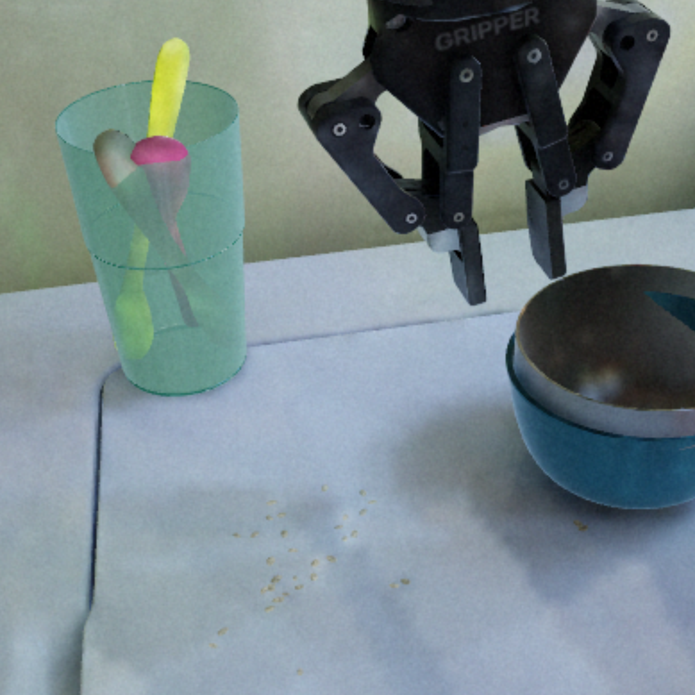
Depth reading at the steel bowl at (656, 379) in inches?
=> 23.8 inches
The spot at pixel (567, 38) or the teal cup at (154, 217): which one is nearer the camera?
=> the spot at pixel (567, 38)
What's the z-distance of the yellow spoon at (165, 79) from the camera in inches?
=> 24.2 inches
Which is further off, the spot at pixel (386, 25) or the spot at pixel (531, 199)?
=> the spot at pixel (531, 199)
